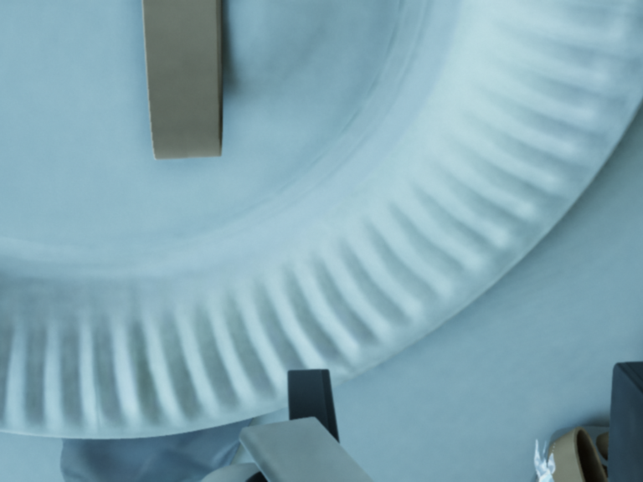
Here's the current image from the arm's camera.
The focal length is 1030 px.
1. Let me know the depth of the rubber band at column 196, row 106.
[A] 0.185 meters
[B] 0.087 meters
A
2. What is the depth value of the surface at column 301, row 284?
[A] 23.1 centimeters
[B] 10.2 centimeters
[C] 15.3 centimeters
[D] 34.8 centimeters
A
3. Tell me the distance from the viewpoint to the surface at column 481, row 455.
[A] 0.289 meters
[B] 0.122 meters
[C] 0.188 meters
A
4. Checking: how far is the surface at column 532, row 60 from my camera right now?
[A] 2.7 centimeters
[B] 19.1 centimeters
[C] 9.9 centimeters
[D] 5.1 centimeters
B
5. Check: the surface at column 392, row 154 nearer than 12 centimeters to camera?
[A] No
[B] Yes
A
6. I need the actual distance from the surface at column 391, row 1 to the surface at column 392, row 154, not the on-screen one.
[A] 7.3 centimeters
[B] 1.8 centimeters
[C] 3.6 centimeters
C
